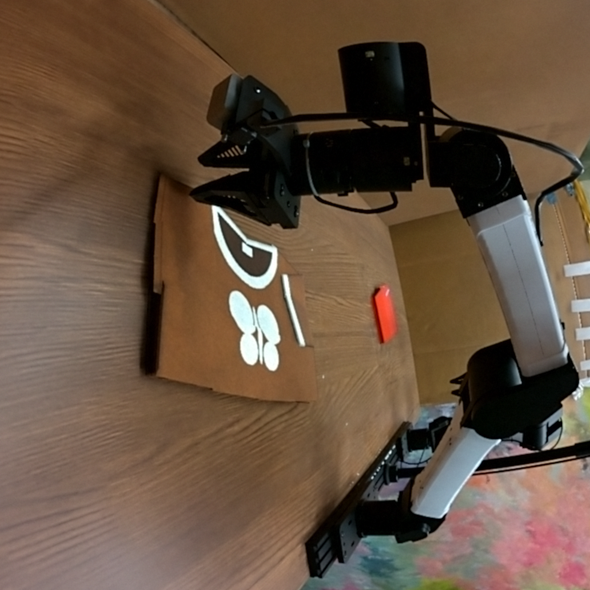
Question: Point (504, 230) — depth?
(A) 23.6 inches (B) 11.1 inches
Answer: B

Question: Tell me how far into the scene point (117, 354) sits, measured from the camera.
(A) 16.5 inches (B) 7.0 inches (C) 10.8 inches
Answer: C

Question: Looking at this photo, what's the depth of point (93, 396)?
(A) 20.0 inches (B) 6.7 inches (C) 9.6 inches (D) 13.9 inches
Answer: C

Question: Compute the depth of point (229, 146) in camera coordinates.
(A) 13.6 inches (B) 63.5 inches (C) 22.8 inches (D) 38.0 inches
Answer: A

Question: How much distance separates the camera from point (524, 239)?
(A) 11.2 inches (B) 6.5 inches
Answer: A

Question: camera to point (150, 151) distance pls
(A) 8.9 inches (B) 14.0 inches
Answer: B

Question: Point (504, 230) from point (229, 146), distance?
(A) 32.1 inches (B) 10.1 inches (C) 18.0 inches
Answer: B

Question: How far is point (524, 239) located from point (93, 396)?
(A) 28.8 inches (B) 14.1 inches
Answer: B

